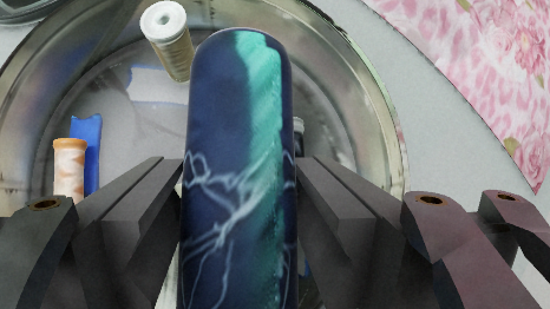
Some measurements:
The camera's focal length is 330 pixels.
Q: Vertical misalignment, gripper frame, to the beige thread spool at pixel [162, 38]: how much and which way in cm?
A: up by 5.5
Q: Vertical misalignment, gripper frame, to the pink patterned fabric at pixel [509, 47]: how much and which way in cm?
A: up by 8.7
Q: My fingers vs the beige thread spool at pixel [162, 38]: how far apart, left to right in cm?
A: left by 3.0
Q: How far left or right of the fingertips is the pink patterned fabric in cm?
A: right by 21.2
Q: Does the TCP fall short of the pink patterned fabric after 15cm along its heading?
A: no
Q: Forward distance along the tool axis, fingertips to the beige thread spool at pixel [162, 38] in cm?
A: 2.2
